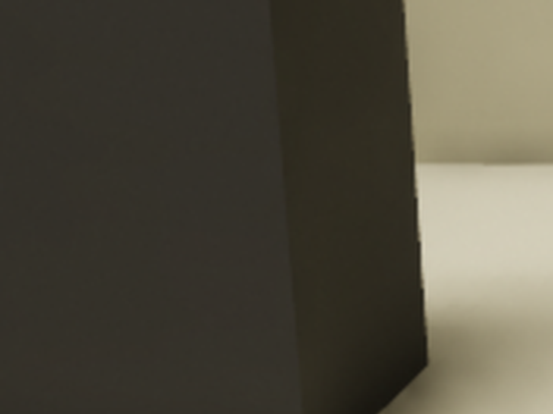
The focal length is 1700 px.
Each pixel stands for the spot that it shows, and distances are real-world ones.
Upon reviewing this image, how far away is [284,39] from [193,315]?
0.091 ft

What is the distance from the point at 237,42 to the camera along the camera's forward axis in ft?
0.512

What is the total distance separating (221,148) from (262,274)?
0.012m

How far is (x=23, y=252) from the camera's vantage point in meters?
0.168

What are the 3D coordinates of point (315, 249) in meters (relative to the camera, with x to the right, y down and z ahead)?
(0.004, 0.004, 0.165)

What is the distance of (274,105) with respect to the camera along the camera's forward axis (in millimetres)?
156

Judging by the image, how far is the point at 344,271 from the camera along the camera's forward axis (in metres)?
0.172

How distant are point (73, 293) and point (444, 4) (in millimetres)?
195

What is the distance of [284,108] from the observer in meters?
0.157

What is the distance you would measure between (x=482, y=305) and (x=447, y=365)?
0.097ft

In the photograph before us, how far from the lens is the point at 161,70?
0.159 meters

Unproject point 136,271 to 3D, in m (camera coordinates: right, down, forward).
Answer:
(-0.014, 0.006, 0.164)

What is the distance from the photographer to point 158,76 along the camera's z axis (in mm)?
159

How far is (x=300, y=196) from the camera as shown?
0.161 m

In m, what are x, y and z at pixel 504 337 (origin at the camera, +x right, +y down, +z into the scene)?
(0.028, 0.016, 0.210)

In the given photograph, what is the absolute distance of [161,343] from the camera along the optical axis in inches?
6.48
